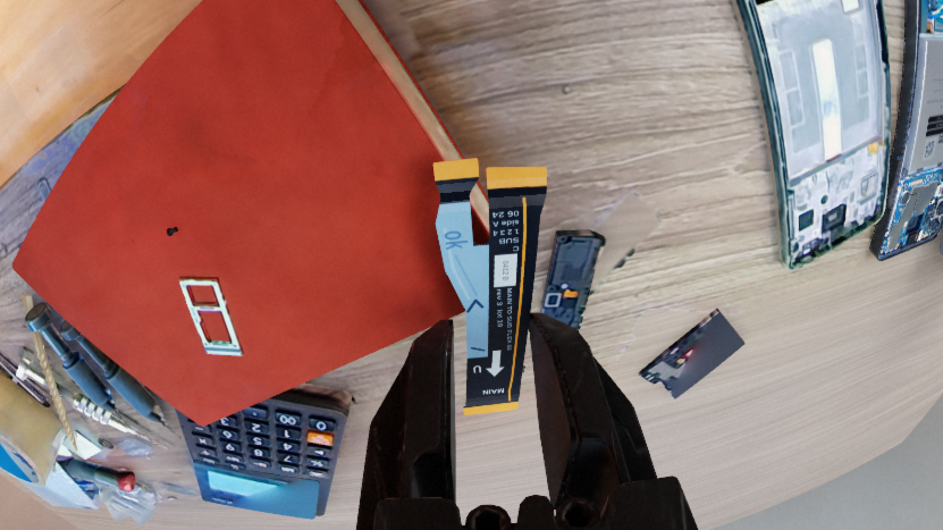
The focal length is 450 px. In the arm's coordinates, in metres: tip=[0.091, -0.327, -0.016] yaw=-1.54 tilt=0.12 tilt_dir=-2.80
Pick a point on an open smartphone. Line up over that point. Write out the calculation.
Open smartphone: at (928, 211)
Spot straight below the gripper: (484, 283)
Gap right in the picture ≈ 0.271 m
Gap up in the picture ≈ 0.015 m
Picture right, in the arm's axes = (cos(yaw), sin(yaw)) = (cos(-1.54), sin(-1.54)) = (0.031, -1.000)
Picture up, in the arm's axes = (-sin(yaw), cos(yaw)) = (1.000, 0.031)
Move = gap right · picture right + gap up · picture up = 0.271 · (0.031, -1.000) + 0.015 · (1.000, 0.031) = (0.023, -0.271) m
Goal = tip + move = (0.091, -0.327) + (0.023, -0.271) = (0.114, -0.598) m
Length of the move = √(0.023² + (-0.271)²) = 0.272 m
Lined up to begin with (within 0.02 m)? 0.272 ≥ 0.02, so no
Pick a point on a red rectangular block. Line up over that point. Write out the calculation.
Red rectangular block: at (323, 170)
Spot straight below the gripper: (484, 283)
Gap right in the picture ≈ -0.041 m
Gap up in the picture ≈ 0.040 m
Picture right, in the arm's axes = (cos(yaw), sin(yaw)) = (cos(-1.54), sin(-1.54)) = (0.031, -1.000)
Picture up, in the arm's axes = (-sin(yaw), cos(yaw)) = (1.000, 0.031)
Move = gap right · picture right + gap up · picture up = -0.041 · (0.031, -1.000) + 0.040 · (1.000, 0.031) = (0.039, 0.042) m
Goal = tip + move = (0.091, -0.327) + (0.039, 0.042) = (0.130, -0.285) m
Length of the move = √(0.039² + 0.042²) = 0.057 m
Lined up to begin with (within 0.02 m)? 0.057 ≥ 0.02, so no
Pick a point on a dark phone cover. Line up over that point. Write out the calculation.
Dark phone cover: at (720, 342)
Spot straight below the gripper: (484, 283)
Gap right in the picture ≈ 0.136 m
Gap up in the picture ≈ -0.079 m
Picture right, in the arm's axes = (cos(yaw), sin(yaw)) = (cos(-1.54), sin(-1.54)) = (0.031, -1.000)
Picture up, in the arm's axes = (-sin(yaw), cos(yaw)) = (1.000, 0.031)
Move = gap right · picture right + gap up · picture up = 0.136 · (0.031, -1.000) + (-0.079) · (1.000, 0.031) = (-0.075, -0.138) m
Goal = tip + move = (0.091, -0.327) + (-0.075, -0.138) = (0.016, -0.465) m
Length of the move = √((-0.075)² + (-0.138)²) = 0.157 m
Lined up to begin with (within 0.02 m)? 0.157 ≥ 0.02, so no
